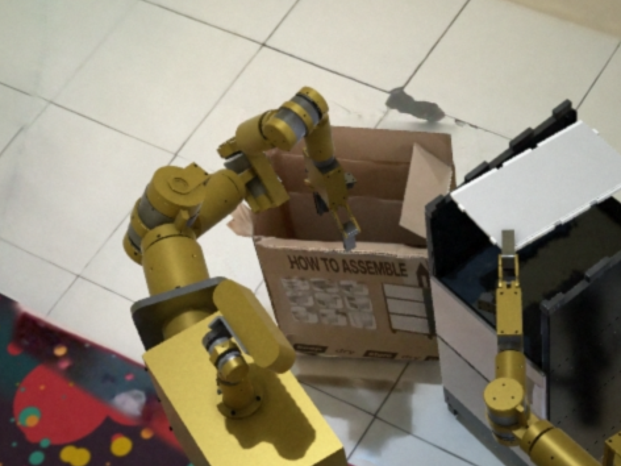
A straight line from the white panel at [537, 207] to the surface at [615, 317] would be 29 centimetres long.
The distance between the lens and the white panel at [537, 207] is 257 centimetres.
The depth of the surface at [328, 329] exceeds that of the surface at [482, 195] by 64 centimetres.
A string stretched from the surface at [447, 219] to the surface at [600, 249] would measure 31 centimetres.
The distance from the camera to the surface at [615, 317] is 270 centimetres.
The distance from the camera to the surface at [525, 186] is 261 centimetres.
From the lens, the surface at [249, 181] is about 273 centimetres away.
